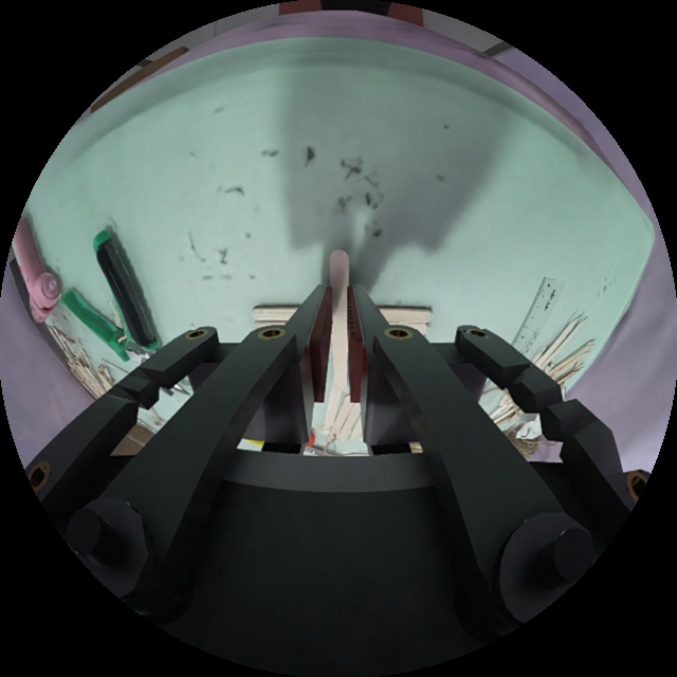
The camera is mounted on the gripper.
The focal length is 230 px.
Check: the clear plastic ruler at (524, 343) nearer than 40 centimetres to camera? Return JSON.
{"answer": true}
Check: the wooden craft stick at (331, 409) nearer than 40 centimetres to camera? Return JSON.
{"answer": true}
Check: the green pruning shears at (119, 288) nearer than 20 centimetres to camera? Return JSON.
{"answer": true}
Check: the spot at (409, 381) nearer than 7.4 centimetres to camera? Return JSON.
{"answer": true}
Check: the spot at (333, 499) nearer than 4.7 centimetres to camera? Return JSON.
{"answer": true}
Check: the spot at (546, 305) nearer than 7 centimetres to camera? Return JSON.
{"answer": false}
